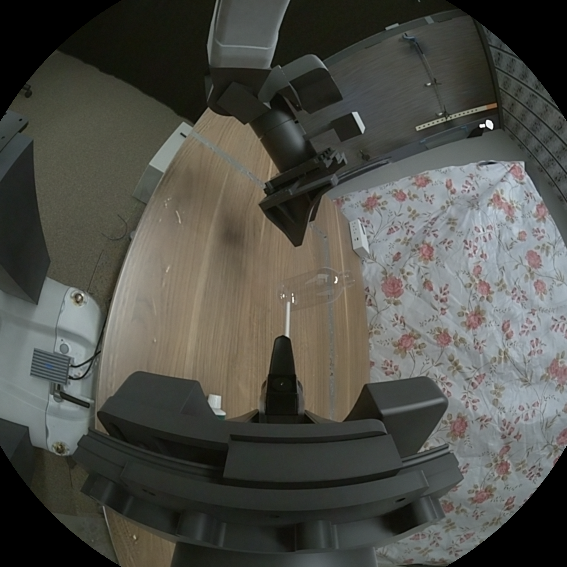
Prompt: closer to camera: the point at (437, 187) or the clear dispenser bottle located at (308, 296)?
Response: clear dispenser bottle located at (308, 296)

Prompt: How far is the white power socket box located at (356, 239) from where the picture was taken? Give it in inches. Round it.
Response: 32

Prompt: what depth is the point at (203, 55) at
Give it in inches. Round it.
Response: 35

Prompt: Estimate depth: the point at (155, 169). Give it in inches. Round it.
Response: 34

